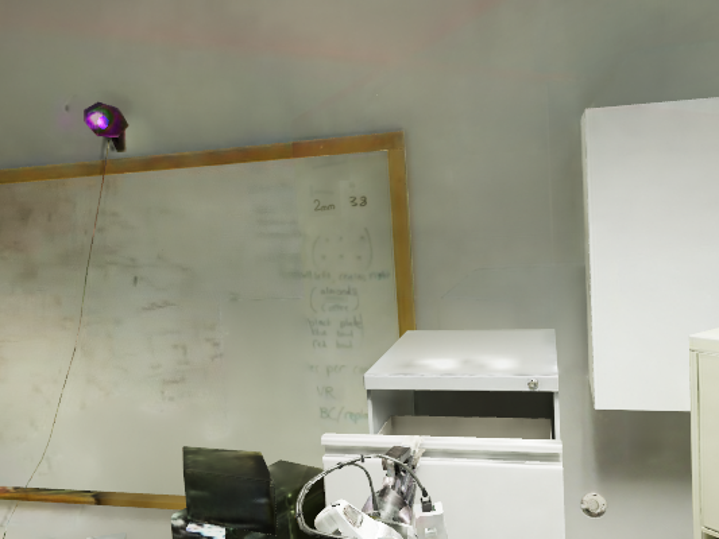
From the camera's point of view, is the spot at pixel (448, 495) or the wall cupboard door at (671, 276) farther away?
the wall cupboard door at (671, 276)
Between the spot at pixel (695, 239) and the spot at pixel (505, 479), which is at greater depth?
the spot at pixel (695, 239)
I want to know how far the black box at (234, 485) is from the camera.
1.75 meters
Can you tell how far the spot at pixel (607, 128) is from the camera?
1.74 meters
